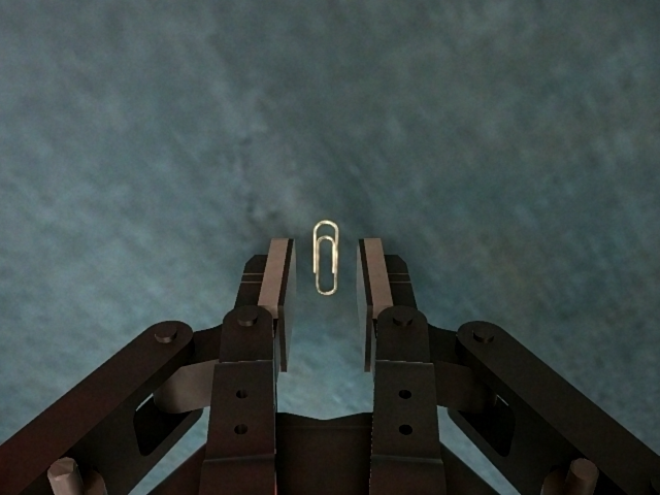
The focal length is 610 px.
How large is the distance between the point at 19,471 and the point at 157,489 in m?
0.025

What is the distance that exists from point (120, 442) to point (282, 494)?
4.0 centimetres

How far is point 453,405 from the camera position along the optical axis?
5.81 inches

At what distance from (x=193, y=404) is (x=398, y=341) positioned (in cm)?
5.1

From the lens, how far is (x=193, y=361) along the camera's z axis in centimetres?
14.2

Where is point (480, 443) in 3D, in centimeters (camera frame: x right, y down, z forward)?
(3.5, 4.6, 14.3)

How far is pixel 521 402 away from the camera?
0.125m

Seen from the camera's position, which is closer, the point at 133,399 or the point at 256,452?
the point at 256,452

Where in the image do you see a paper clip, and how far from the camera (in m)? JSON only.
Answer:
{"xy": [316, 242], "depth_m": 0.196}

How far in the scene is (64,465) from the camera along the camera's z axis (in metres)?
0.110

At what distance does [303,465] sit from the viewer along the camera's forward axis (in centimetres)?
11.2

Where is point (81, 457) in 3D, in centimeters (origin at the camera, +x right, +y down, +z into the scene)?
(-4.7, 4.0, 11.7)

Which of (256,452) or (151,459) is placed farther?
(151,459)

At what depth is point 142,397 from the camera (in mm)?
130

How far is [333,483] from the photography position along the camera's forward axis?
0.108 meters

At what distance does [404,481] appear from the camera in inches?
3.88

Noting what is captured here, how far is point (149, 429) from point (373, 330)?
2.29 inches
